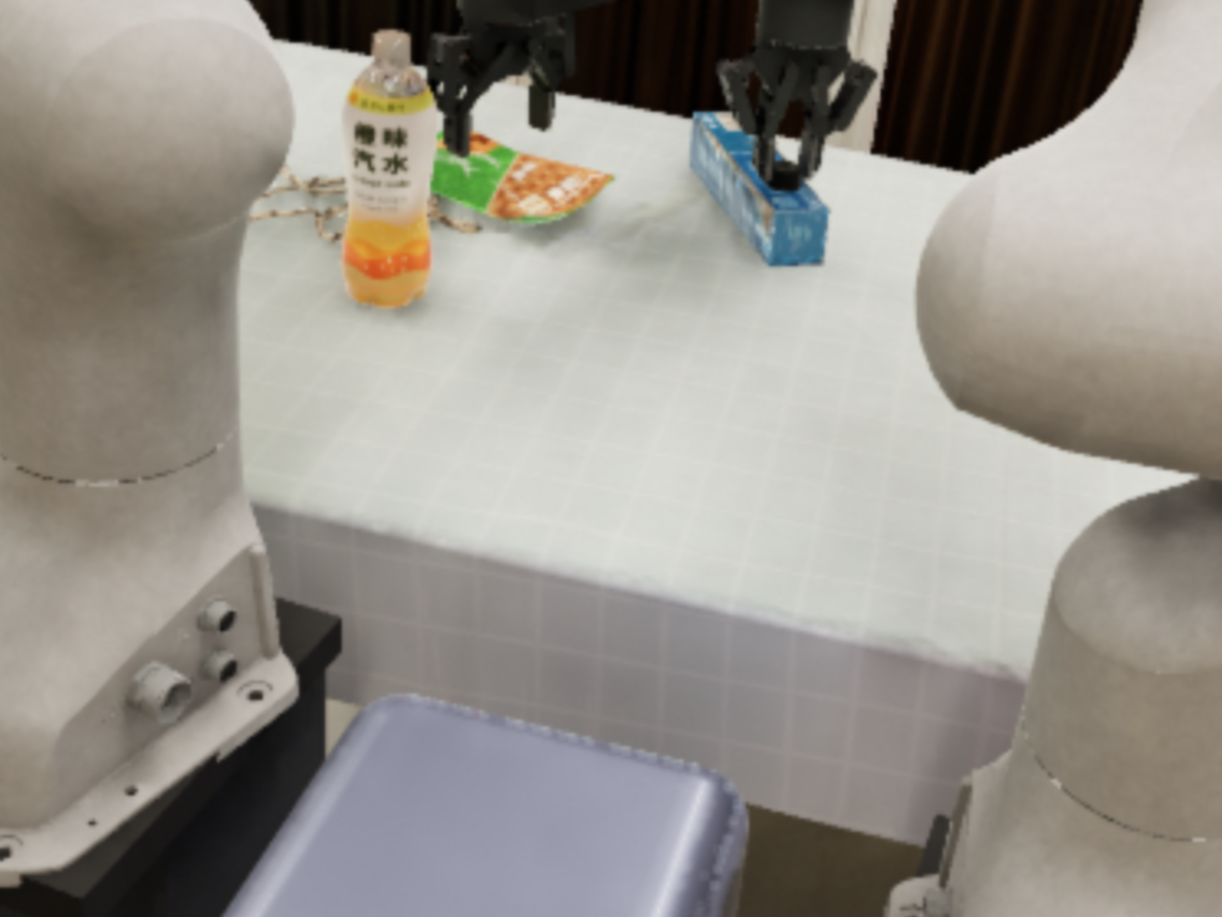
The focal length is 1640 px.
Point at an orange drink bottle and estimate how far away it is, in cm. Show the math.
Position in the image: (389, 231)
Opposite edges: (389, 29), (389, 308)
Apparent size = 308 - 29 = 279 px
Real size ~ 20.7 cm
Depth = focal length * real size / apparent size = 1640 * 20.7 / 279 = 121.7 cm
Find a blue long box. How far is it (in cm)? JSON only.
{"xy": [727, 179], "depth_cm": 142.0}
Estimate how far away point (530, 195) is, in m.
1.346
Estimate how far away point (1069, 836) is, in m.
0.644
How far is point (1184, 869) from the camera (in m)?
0.632
